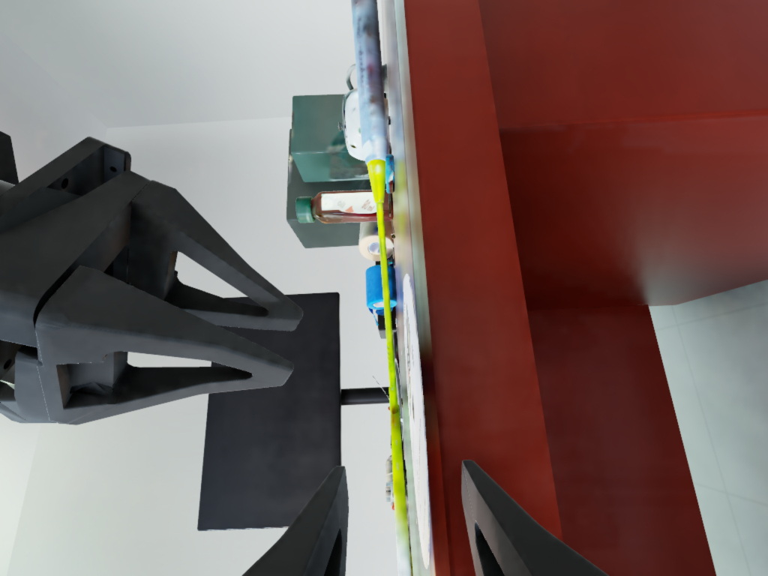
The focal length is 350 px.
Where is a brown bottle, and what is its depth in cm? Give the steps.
Pixel: (363, 204)
Opposite edges: (343, 190), (344, 222)
Apparent size = sqrt((344 - 343)^2 + (222 - 190)^2) = 32 px
Physical size: about 4.3 cm
Distance = focal length * physical size / apparent size = 350 * 4.3 / 32 = 47.0 cm
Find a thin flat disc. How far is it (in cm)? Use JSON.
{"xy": [427, 520], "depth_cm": 10.3}
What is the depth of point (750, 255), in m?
0.551
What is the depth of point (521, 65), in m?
0.259
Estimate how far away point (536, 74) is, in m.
0.256
